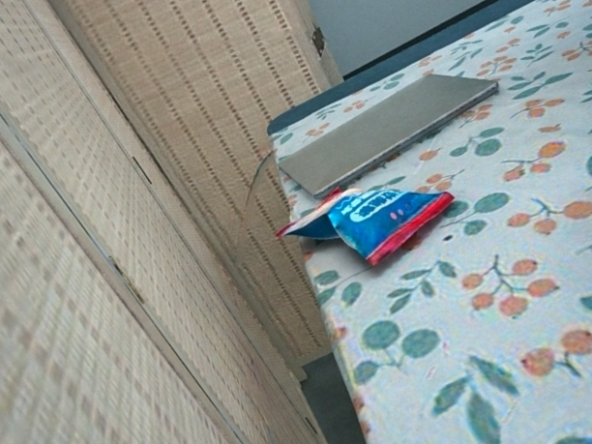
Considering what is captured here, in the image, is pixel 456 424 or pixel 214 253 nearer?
pixel 456 424

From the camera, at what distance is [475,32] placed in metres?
1.09

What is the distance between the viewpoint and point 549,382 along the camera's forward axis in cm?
35.0

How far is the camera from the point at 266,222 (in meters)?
1.45

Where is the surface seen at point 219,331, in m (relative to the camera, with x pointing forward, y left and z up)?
(0.754, 0.102, -0.145)

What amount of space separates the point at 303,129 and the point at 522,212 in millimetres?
611

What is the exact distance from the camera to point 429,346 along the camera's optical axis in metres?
0.43

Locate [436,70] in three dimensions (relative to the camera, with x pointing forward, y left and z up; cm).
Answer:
(100.4, -25.3, 27.3)

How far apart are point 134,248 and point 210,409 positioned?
0.586 feet

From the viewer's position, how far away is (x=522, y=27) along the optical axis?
977mm

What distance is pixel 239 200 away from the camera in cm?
142.1

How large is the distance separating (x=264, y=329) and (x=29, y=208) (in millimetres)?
1292

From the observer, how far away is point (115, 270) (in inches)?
16.59

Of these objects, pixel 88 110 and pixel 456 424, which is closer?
pixel 456 424

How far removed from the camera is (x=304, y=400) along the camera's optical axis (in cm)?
146.6

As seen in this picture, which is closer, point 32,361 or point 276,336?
point 32,361

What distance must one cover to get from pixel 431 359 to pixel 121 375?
0.724 ft
